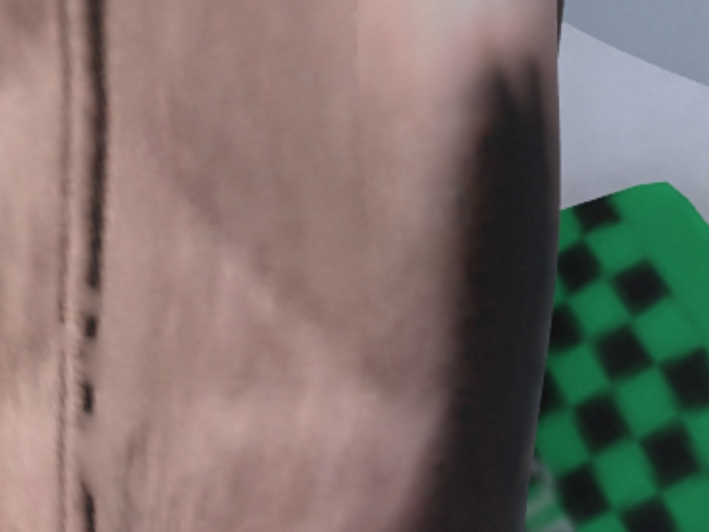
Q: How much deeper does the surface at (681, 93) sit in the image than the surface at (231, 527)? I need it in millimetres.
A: 57
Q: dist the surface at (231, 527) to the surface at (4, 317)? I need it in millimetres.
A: 55
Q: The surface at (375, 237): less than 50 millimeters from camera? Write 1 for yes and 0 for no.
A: 0
